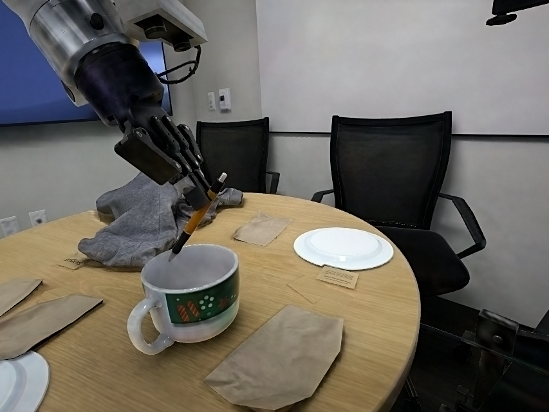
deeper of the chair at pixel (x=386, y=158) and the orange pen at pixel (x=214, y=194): The chair
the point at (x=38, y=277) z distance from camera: 0.528 m
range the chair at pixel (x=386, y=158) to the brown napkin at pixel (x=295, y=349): 1.080 m
